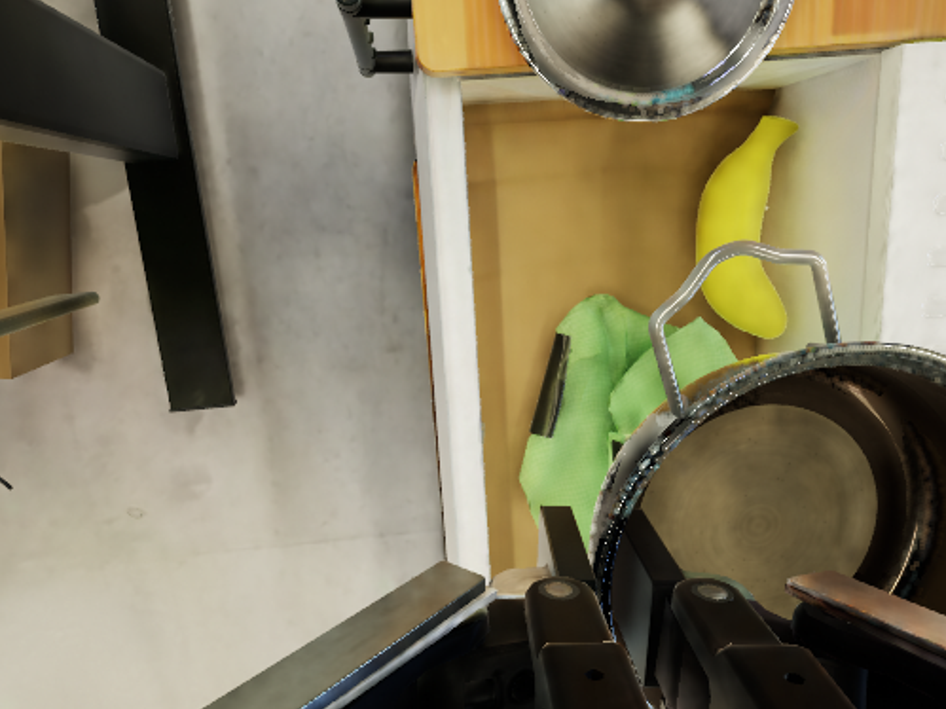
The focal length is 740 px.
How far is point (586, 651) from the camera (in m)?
0.099
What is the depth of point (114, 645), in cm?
90.3
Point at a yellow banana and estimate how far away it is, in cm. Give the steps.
Pixel: (734, 177)
Edge pixels: (709, 180), (767, 200)
Size in pixels = √((767 − 709)² + (200 − 180)²) = 61 px
Actual size ≈ 2.7 cm
Distance from the camera = focal length × actual size ÷ size in pixels = 740 × 2.7 ÷ 61 = 32.8 cm
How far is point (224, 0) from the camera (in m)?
0.740
